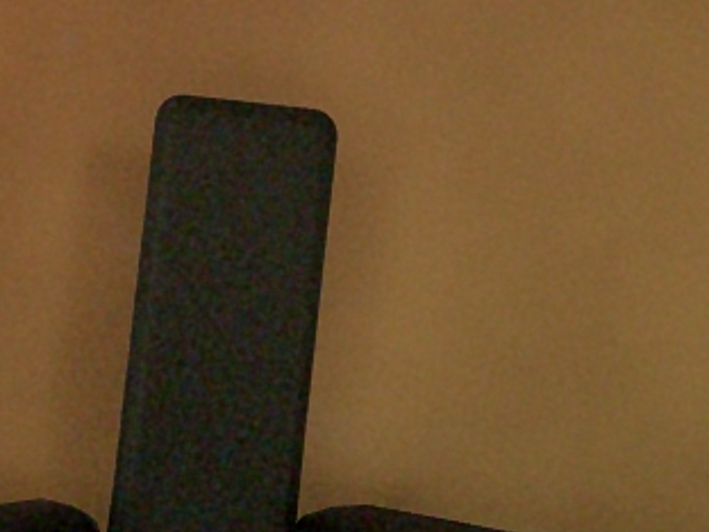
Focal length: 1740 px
From the viewpoint of this photo, point (289,524) is 18.5 centimetres away.
The dark rectangular bar near (237,278) lies at roughly 18.5 centimetres from the camera.
As the crow flies, the dark rectangular bar near (237,278) to point (485,426) is 6.9 centimetres.
Point (192,189) is at a depth of 18.5 centimetres.
Subtracting the depth of point (228,237) from that of point (407,417) gives 5.7 centimetres.
In camera coordinates, point (485,426) has a depth of 24.3 centimetres.
The depth at point (264,492) is 18.4 centimetres.
